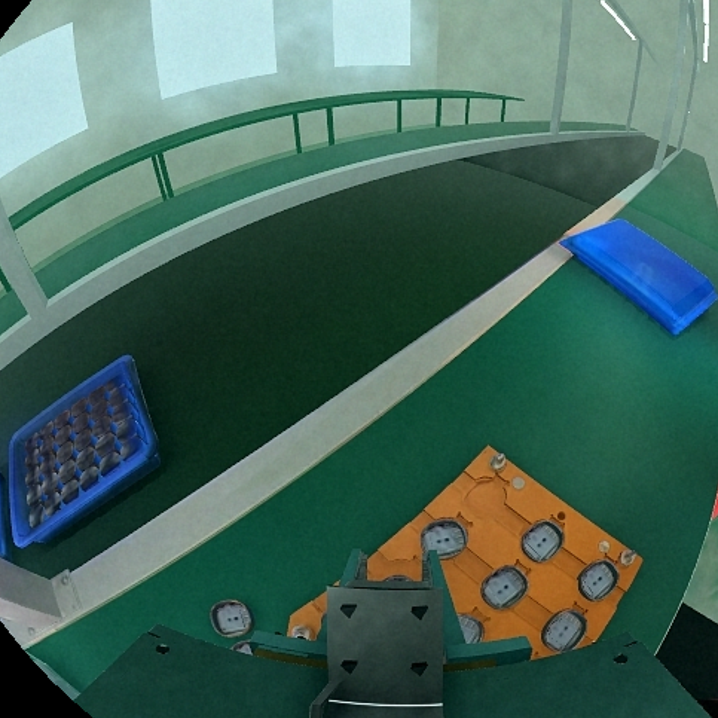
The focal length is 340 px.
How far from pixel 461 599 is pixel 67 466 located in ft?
1.274

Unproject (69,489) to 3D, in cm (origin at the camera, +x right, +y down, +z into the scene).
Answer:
(-30.2, 13.9, 24.8)

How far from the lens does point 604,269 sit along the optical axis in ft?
1.228

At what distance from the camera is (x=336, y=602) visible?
0.067 meters

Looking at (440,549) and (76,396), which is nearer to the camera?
(440,549)

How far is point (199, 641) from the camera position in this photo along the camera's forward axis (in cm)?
7.3

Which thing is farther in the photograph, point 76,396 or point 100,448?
point 76,396

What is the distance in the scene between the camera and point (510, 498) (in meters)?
0.201

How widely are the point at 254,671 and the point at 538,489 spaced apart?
204 mm

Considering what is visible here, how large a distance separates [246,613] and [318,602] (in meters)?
0.053

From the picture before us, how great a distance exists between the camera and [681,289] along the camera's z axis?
292 millimetres

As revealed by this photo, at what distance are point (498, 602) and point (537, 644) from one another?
0.039 m

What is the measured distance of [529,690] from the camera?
0.165ft

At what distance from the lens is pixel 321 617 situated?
0.160 m

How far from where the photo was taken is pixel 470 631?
148 millimetres

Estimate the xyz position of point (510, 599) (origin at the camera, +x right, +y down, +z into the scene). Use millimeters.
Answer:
(84, 148, 156)

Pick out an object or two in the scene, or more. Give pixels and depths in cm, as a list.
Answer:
- grey round component [589, 583]: 14.9 cm
- rounded component [229, 619]: 17.1 cm
- blue tray [134, 476]: 27.5 cm

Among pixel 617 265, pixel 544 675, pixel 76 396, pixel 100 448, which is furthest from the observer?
pixel 617 265
